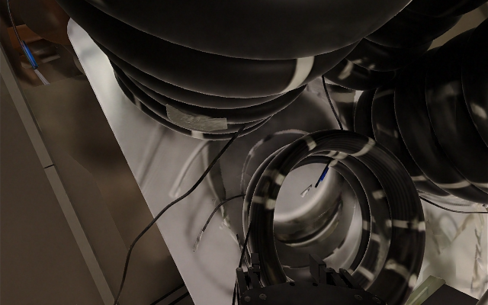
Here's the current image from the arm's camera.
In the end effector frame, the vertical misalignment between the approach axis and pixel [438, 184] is 7.4 cm up.
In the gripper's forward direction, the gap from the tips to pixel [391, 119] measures 12.0 cm.
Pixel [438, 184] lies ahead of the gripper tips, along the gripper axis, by 11.0 cm.
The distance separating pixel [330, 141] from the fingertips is 17.9 cm.
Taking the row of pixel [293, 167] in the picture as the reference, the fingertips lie below it.
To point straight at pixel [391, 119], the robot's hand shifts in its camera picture up.
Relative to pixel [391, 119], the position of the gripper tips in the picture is lower.
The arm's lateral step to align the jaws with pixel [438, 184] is 30.1 cm right.
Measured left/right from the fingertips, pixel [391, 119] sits 24.5 cm right.
